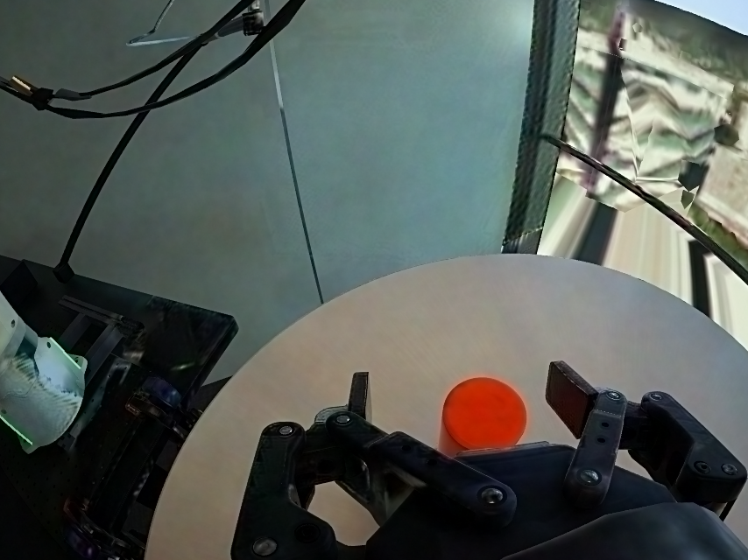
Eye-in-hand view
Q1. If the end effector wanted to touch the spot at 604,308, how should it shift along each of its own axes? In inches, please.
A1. 11.2 in right, 1.8 in down, 11.1 in forward

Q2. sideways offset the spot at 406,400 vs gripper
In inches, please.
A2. 0.5 in left

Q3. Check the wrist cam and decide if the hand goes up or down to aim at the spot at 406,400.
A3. down

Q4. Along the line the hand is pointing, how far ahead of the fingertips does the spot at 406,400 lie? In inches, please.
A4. about 7.1 in

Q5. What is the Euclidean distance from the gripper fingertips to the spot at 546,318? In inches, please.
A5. about 13.0 in

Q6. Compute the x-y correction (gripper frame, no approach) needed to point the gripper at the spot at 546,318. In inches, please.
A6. 7.2 in right, 2.2 in down

